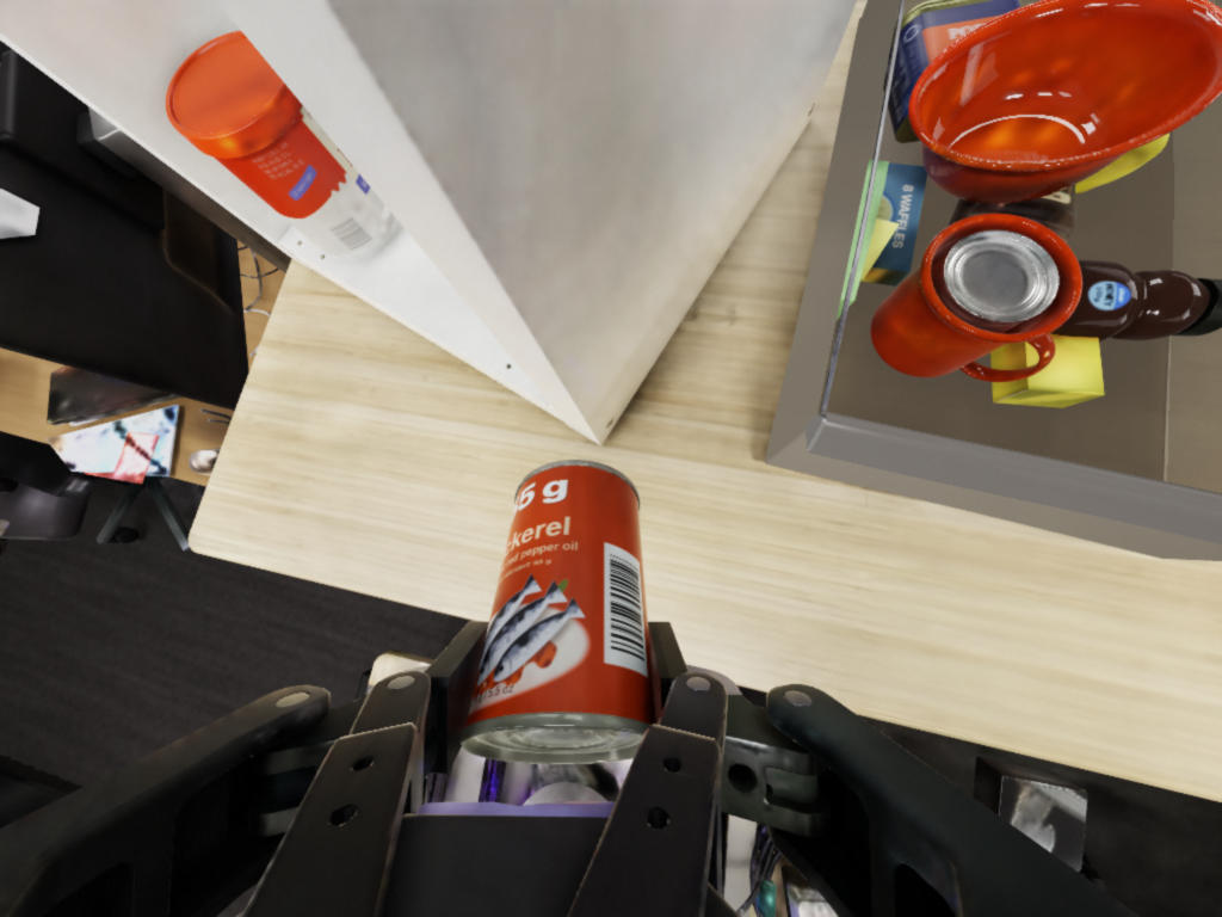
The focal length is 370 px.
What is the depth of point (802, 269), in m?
0.343
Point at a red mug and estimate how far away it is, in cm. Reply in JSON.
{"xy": [911, 342], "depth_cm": 27.8}
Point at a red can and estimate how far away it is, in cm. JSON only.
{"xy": [585, 679], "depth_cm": 9.1}
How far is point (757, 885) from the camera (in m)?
0.415
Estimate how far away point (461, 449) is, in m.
0.344
